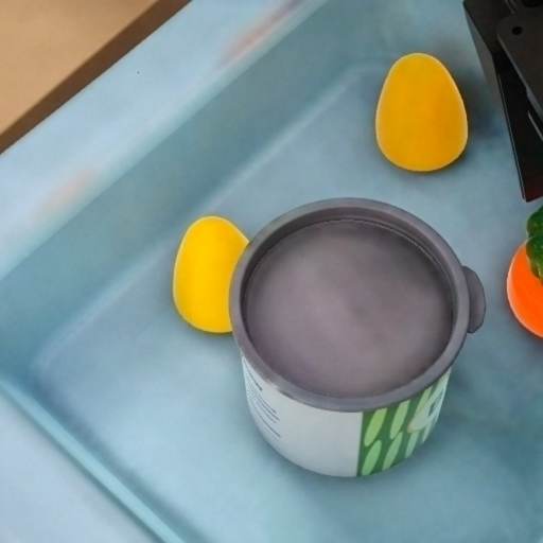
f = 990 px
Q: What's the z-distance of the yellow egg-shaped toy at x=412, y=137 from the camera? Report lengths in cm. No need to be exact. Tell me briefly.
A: Approximately 35 cm.
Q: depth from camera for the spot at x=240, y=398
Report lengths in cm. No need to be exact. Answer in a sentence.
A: It's 32 cm away.
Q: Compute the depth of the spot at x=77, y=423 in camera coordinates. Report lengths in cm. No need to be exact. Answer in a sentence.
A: The camera is 32 cm from the spot at x=77, y=423.
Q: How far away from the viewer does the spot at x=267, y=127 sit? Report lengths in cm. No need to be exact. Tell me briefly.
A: Maybe 36 cm.
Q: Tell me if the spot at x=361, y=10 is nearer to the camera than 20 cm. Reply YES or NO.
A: NO
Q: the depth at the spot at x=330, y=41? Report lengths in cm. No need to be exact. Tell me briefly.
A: Close to 36 cm.
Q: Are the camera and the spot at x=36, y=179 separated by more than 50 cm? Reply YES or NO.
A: NO
